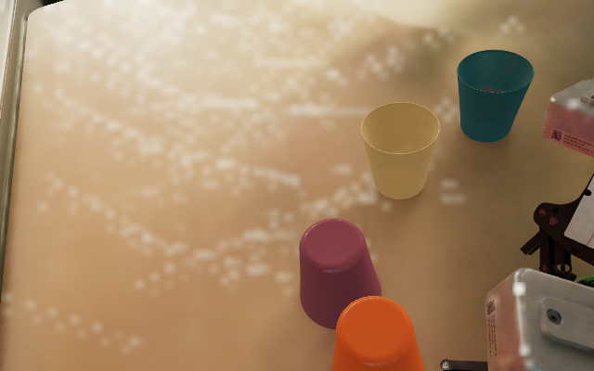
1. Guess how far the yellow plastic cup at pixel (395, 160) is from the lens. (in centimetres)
48.6cm
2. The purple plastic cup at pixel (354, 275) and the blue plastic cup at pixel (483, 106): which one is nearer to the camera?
the purple plastic cup
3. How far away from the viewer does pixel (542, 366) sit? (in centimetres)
16.1cm
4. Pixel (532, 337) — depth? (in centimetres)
16.7cm
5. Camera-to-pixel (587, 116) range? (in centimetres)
24.8cm
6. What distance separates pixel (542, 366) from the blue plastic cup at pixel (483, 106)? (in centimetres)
41.9cm
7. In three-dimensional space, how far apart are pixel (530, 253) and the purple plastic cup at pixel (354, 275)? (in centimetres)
14.0cm
